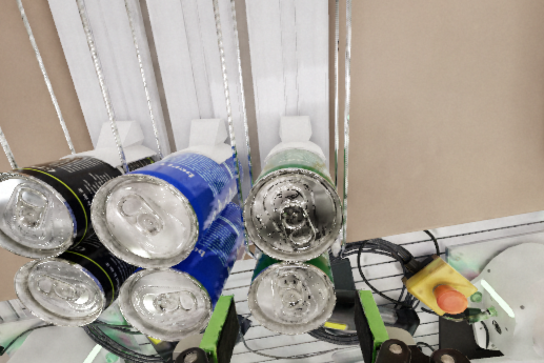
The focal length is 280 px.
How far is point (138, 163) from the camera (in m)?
0.228
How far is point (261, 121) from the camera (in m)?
0.249
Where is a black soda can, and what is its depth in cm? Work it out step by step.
Location: (8, 202)
Edges: (42, 163), (61, 253)
Span in the image = sqrt((61 - 42)**2 + (253 - 163)**2) = 92 px
True span ~ 5.4 cm
Depth = focal length * true span / span in the image = 280 * 5.4 / 92 = 16.4 cm
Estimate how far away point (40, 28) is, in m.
0.226
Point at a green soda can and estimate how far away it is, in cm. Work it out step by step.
Location: (291, 305)
Edges: (248, 293), (335, 293)
Span in the image = 335 - 248 = 87 px
True span ~ 5.1 cm
Depth = focal length * true span / span in the image = 280 * 5.1 / 87 = 16.4 cm
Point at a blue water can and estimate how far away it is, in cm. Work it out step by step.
Location: (158, 194)
Edges: (152, 164), (186, 257)
Span in the image = sqrt((186 - 152)**2 + (257 - 164)**2) = 99 px
True span ~ 5.3 cm
Depth = focal length * true span / span in the image = 280 * 5.3 / 99 = 15.0 cm
